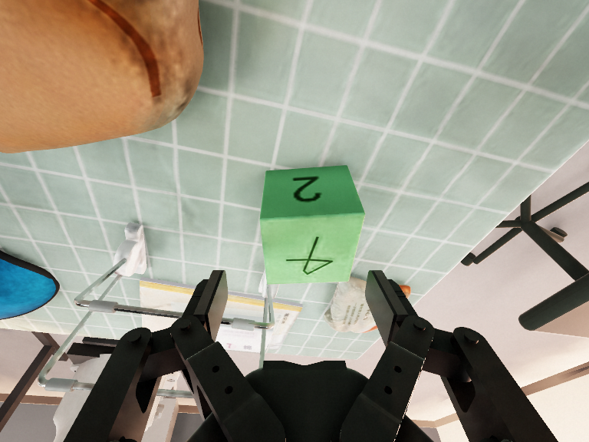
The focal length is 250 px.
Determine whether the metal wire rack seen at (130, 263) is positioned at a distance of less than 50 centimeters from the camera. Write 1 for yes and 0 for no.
1
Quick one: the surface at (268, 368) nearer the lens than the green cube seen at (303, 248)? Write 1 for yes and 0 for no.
1
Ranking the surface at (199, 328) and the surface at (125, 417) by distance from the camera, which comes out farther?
the surface at (199, 328)
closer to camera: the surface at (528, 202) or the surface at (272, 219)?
the surface at (272, 219)
